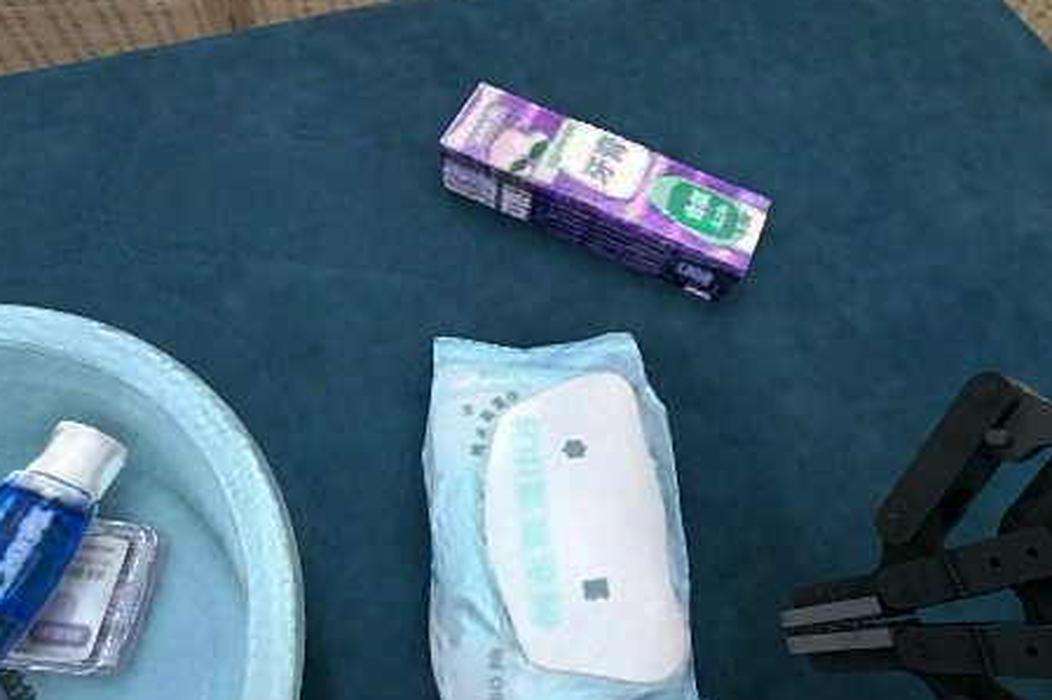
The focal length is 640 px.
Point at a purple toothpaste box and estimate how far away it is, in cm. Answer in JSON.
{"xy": [664, 218], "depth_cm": 34.9}
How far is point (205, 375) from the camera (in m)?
0.33
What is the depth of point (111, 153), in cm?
38.6
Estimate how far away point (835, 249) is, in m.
0.41
